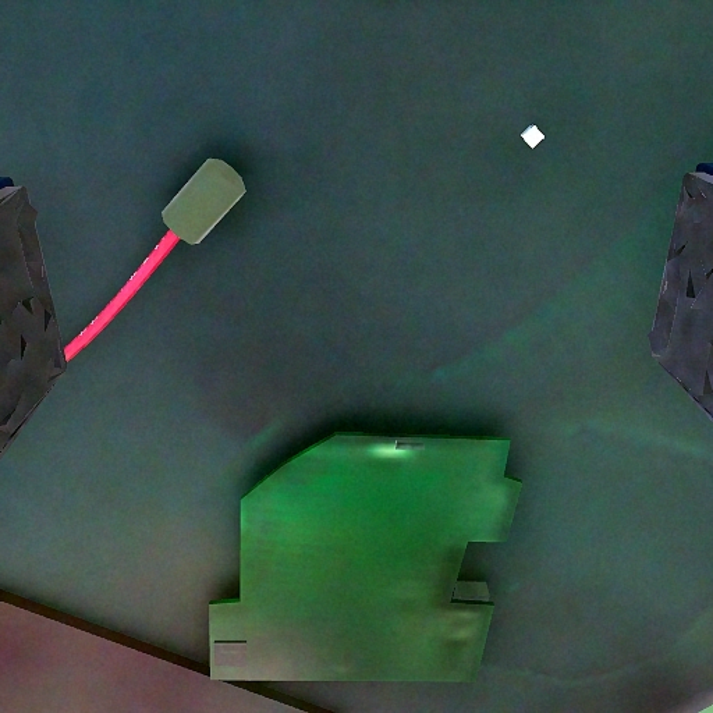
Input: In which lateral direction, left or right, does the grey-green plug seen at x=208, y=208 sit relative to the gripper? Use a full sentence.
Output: The grey-green plug seen at x=208, y=208 is positioned to the gripper's left.
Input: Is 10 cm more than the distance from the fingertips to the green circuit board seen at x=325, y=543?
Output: yes
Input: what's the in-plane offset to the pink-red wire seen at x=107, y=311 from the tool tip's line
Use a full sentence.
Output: Aiming the tool tip at the pink-red wire seen at x=107, y=311 without moving forward requires 4.5 cm left and 1.9 cm down.
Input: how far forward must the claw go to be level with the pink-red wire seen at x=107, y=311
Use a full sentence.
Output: Measured along the approach axis, the fingertips are short of the pink-red wire seen at x=107, y=311 by 3.4 cm.
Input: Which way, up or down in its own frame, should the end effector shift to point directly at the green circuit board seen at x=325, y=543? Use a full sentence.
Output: In gripper coordinates, the vertical direction toward the green circuit board seen at x=325, y=543 is down.
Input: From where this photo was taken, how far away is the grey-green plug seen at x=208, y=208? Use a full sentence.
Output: From where the picture was taken, the grey-green plug seen at x=208, y=208 is about 11.3 cm away.
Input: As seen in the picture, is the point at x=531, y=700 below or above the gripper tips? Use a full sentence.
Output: In the picture, the point at x=531, y=700 is below the gripper tips.
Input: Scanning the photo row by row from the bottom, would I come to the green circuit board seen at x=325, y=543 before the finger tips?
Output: Yes.
